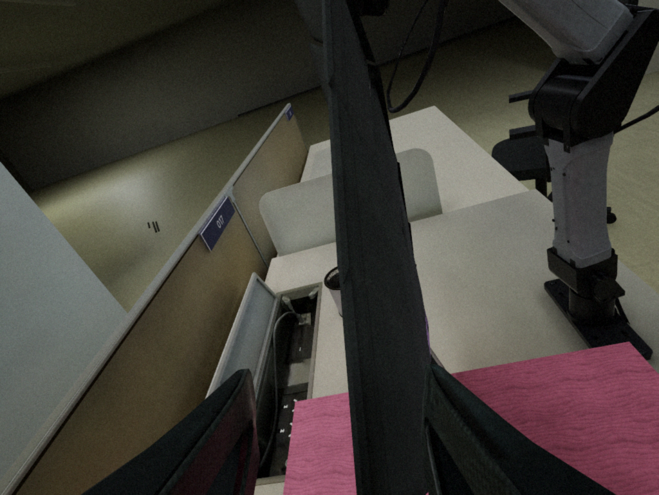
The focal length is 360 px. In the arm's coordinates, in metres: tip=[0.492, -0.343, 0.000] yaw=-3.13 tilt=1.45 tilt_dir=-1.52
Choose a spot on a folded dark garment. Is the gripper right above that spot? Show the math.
Folded dark garment: pixel (390, 266)
Spot straight below the gripper: (352, 423)
Offset right in the picture ≈ 0.021 m
Offset up in the picture ≈ 0.095 m
Picture right, in the arm's axes = (cos(yaw), sin(yaw)) = (cos(-3.13), sin(-3.13)) = (-1.000, -0.012)
Picture up, in the arm's axes = (-sin(yaw), cos(yaw)) = (0.012, -1.000)
Move = offset right * picture right + offset up * picture up = 0.021 * (-1.000, -0.012) + 0.095 * (0.012, -1.000) = (-0.020, -0.095) m
New position = tip + move = (0.492, -0.343) + (-0.020, -0.095) = (0.472, -0.438) m
Length of the move = sqrt((-0.020)^2 + (-0.095)^2) = 0.097 m
Lined up (within 0.02 m)? 0.097 >= 0.02, so no
